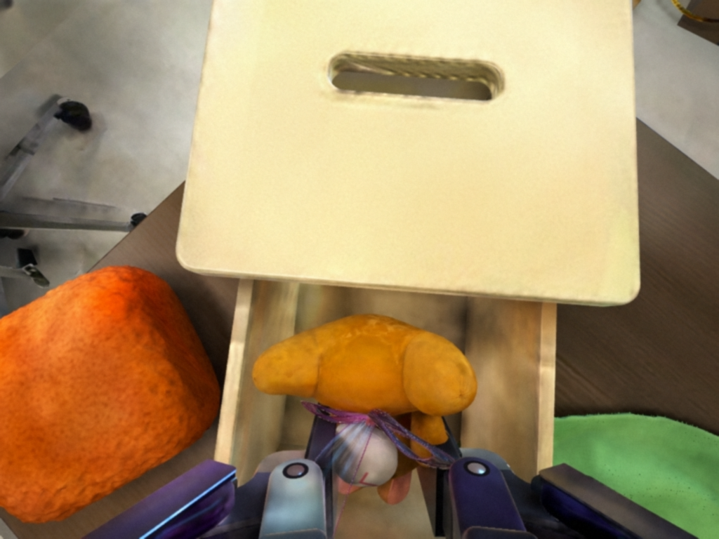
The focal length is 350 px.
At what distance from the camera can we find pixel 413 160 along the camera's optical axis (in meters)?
0.117

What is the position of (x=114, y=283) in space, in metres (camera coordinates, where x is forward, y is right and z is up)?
(0.172, -0.120, -0.007)

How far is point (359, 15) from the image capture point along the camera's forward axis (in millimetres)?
124

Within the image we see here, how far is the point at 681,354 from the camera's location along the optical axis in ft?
0.704

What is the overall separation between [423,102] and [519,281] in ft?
0.222

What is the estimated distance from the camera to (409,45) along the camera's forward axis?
123 mm

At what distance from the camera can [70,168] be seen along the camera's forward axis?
3.270 ft

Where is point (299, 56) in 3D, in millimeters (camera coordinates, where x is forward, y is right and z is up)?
(122, -21, 73)

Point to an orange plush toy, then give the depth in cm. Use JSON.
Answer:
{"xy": [373, 410], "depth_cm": 9.7}

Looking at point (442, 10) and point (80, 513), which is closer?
point (442, 10)

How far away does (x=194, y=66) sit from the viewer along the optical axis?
3.447 ft

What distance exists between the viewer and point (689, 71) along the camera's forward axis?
41.08 inches

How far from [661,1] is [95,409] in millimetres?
1655

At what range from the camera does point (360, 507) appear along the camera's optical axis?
0.141 metres

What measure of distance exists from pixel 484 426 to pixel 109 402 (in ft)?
0.564

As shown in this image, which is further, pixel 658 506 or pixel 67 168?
pixel 67 168

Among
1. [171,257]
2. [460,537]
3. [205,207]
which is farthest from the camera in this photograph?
[171,257]

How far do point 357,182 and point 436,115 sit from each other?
3.6cm
